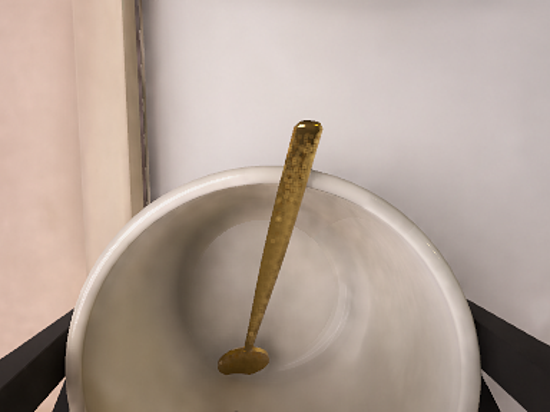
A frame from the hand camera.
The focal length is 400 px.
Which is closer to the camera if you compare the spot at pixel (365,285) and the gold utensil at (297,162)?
gold utensil at (297,162)

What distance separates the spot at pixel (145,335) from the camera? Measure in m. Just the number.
0.129

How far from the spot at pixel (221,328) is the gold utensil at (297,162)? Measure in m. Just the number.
0.102

